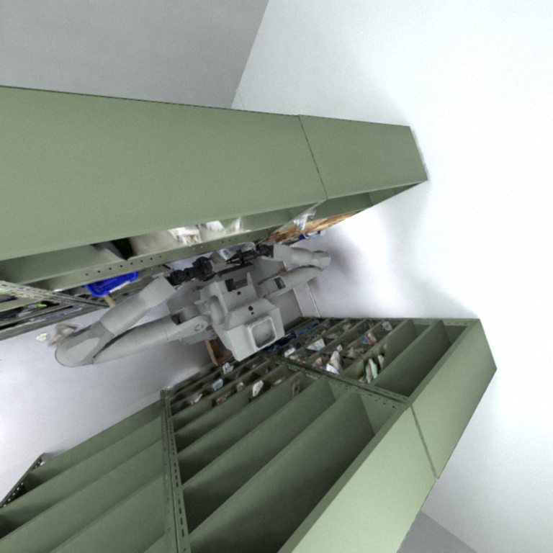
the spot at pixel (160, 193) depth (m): 0.581
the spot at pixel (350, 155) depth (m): 1.020
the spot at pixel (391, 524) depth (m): 0.788
